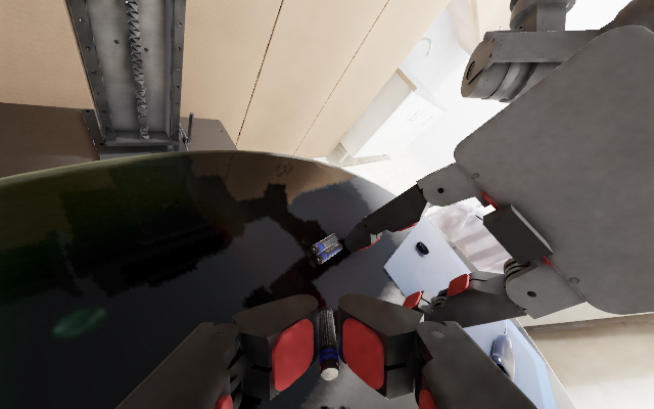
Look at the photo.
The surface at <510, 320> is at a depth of forty-nine centimetres.
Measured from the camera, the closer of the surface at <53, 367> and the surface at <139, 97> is the surface at <53, 367>.
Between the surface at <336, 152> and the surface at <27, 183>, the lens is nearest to the surface at <27, 183>.
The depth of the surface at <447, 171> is nineteen centimetres.
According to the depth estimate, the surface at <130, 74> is thirty-nine centimetres from the camera.
